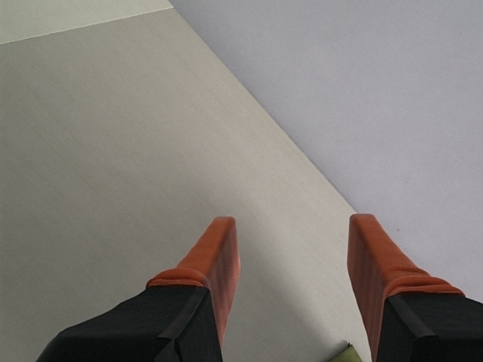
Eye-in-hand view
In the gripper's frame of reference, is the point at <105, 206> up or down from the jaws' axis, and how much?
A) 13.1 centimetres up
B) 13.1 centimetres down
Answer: B
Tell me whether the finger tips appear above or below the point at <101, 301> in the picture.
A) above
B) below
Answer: A
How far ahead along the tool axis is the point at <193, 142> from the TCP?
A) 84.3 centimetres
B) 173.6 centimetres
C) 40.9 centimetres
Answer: C
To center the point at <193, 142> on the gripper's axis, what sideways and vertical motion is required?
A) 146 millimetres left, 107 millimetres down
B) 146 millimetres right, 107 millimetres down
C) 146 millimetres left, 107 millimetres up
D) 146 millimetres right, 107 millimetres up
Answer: A
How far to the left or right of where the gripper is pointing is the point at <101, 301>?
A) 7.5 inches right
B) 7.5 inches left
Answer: B
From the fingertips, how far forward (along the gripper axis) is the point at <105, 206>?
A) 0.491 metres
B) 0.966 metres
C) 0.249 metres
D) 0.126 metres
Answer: C
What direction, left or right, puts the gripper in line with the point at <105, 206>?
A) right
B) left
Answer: B
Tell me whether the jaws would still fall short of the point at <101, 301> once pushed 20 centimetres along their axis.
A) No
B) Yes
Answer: A
